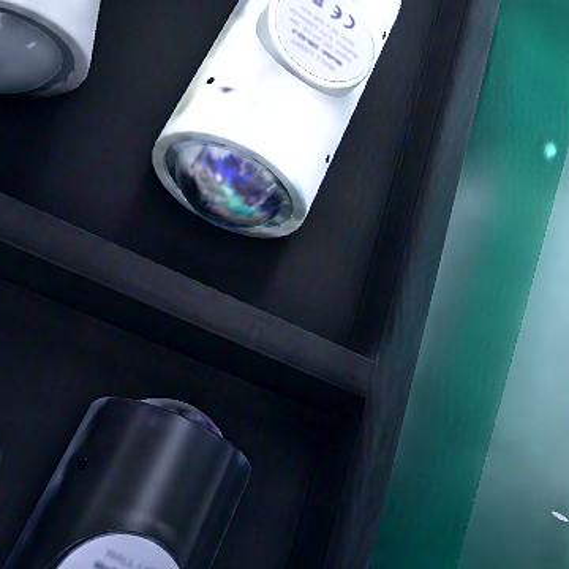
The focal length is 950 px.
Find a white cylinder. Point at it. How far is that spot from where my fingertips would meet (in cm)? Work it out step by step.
Where the fingertips would meet: pixel (462, 325), depth: about 8.0 cm
White cylinder: pixel (277, 117), depth: about 29.1 cm
Forward = object depth - fingertip depth = 29.1 - 8.0 = 21.1 cm
Right of the fingertips: about -4.4 cm
Down from the fingertips: about -5.5 cm
Straight-line distance = sqrt(forward^2 + right^2 + down^2) = sqrt(21.1^2 + (-4.4)^2 + (-5.5)^2) = 22.2 cm
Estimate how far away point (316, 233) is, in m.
0.348
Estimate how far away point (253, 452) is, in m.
0.308
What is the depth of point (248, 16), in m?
0.312
